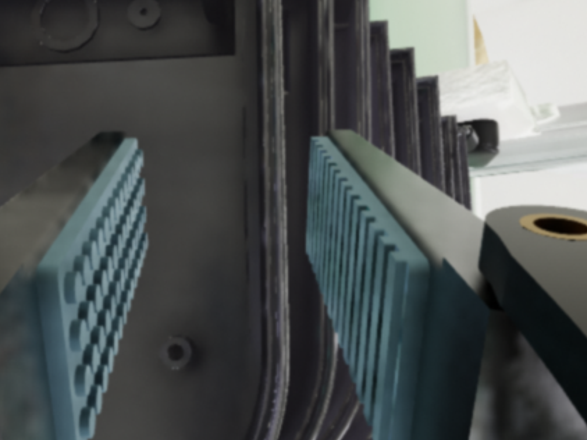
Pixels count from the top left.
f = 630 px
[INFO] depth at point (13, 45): 7 in
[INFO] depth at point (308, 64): 8 in
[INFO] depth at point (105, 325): 3 in
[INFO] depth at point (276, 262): 6 in
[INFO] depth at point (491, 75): 15 in
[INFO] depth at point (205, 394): 6 in
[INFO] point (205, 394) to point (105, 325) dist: 4 in
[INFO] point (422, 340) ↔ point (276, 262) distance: 3 in
